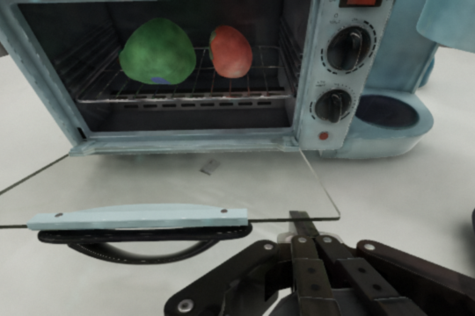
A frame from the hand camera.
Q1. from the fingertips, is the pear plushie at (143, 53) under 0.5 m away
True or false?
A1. true

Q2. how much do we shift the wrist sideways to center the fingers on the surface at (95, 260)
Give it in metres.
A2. 0.176 m to the left

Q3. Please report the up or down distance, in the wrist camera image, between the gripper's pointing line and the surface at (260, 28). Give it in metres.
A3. 0.198 m up

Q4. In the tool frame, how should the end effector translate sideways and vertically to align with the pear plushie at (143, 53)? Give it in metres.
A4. 0.138 m to the left, 0.135 m up

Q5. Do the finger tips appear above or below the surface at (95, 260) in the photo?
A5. above

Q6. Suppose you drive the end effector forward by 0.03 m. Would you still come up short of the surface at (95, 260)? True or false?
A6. true

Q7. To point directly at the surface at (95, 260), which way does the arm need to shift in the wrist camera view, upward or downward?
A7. down

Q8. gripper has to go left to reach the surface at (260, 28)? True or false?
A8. true

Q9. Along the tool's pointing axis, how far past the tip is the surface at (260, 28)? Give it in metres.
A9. 0.217 m

